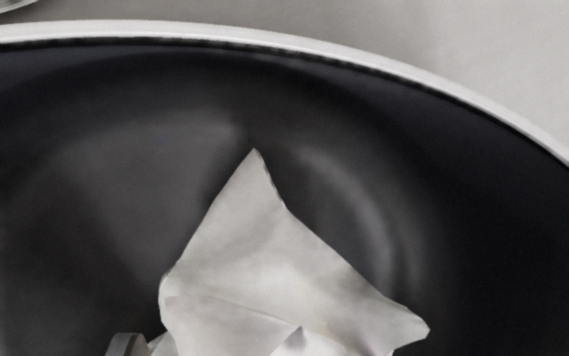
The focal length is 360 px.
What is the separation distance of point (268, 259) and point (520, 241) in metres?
0.08

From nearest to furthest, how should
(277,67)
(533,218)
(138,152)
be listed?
1. (533,218)
2. (277,67)
3. (138,152)

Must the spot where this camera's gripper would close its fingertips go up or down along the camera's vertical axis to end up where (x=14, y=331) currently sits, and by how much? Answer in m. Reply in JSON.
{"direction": "down", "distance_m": 0.022}

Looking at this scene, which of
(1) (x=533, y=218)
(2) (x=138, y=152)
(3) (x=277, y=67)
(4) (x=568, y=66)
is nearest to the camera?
(1) (x=533, y=218)

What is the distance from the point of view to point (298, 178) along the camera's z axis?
0.539 feet

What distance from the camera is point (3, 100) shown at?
10.8 centimetres

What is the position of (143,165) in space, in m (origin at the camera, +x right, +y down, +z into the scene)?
(-0.058, -0.005, 0.149)

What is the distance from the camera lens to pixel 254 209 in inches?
4.77

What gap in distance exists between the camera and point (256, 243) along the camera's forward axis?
109mm

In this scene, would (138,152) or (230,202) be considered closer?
(230,202)

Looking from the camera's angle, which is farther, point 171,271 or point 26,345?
point 26,345

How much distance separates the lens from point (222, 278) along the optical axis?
0.11 metres

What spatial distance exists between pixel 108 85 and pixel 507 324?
17.6 cm

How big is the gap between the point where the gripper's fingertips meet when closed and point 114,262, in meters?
0.08

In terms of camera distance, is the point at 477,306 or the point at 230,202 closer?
the point at 230,202

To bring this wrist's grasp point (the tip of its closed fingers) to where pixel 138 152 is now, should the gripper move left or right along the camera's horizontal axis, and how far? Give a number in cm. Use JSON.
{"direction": "left", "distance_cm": 5.0}

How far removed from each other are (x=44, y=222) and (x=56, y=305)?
0.04 metres

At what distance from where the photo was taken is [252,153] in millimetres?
129

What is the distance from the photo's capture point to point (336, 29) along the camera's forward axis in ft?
0.49

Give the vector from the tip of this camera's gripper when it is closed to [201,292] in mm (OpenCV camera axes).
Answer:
(-17, -10, 4)

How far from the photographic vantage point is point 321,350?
0.259 feet

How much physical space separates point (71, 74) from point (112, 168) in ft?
0.15

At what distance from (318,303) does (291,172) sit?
8.4cm

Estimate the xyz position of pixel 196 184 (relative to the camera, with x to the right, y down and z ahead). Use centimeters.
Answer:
(-3.8, 0.3, 15.6)

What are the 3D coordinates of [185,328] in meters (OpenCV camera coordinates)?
(-0.023, 0.034, 0.083)

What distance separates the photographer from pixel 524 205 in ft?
0.32

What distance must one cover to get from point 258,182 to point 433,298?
120 millimetres
